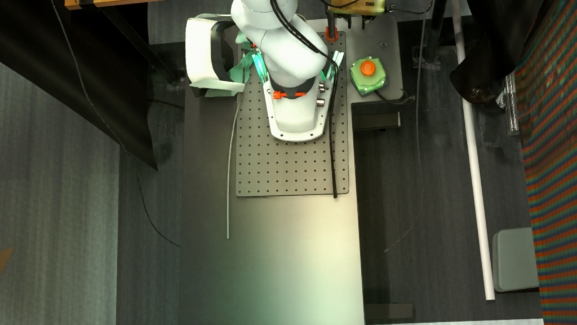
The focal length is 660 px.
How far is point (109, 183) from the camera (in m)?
2.736
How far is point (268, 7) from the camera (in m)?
1.240
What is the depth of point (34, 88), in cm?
288.0
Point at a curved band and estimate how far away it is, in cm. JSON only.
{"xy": [199, 41], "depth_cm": 164.9}
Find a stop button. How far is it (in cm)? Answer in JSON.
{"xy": [360, 74], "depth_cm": 174.1}
